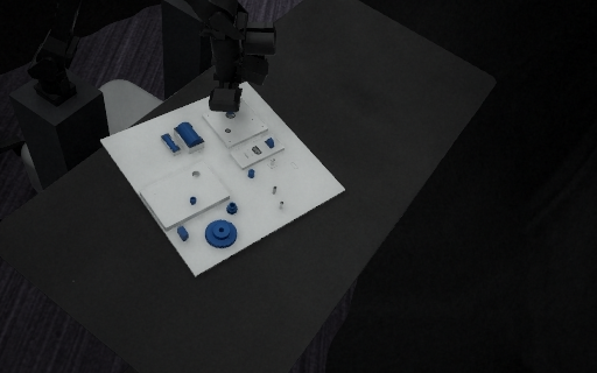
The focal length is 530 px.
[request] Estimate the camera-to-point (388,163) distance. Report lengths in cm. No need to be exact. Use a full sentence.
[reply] Point (388,163) has a depth from the camera of 126 cm.
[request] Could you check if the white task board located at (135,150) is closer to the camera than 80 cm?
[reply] nope
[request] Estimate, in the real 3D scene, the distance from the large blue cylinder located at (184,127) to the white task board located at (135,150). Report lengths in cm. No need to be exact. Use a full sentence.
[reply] As the crow flies, the large blue cylinder located at (184,127) to the white task board located at (135,150) is 12 cm.
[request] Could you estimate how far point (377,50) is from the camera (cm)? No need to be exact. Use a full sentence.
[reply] In camera coordinates, point (377,50) has a depth of 150 cm.
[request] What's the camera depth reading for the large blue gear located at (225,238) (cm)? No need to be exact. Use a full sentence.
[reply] The z-distance from the camera to the large blue gear located at (225,238) is 105 cm.
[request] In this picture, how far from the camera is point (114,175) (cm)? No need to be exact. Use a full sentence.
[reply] Looking through the camera, point (114,175) is about 111 cm away.
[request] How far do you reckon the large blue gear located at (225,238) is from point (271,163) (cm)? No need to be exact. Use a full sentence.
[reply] The direct distance between the large blue gear located at (225,238) and point (271,163) works out to 22 cm.
